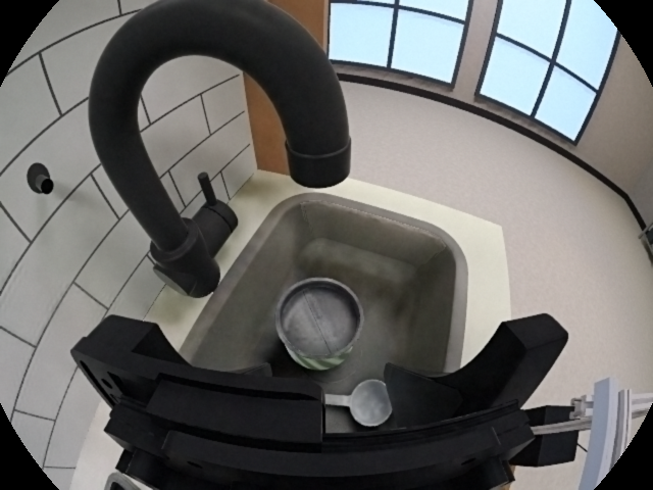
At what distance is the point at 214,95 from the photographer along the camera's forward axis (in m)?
0.16

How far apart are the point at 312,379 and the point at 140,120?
0.766ft

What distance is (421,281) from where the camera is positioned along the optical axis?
0.24 meters

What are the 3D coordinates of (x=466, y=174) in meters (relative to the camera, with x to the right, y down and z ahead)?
(0.947, -0.478, 1.458)

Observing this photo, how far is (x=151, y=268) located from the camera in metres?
0.15

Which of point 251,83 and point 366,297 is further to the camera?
point 366,297

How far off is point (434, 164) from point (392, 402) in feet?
5.40

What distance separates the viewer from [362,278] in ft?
0.86

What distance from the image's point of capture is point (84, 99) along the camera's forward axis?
66 millimetres

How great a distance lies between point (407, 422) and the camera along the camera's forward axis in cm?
9.6

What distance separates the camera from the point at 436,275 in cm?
21.7

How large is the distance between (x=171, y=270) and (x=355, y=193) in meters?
0.18

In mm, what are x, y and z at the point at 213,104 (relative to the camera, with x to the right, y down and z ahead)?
(-90, -112, 163)

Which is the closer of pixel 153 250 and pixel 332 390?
pixel 153 250

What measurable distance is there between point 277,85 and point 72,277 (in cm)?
14.8

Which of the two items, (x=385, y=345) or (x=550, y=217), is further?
(x=550, y=217)

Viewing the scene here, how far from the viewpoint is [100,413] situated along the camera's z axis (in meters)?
0.10
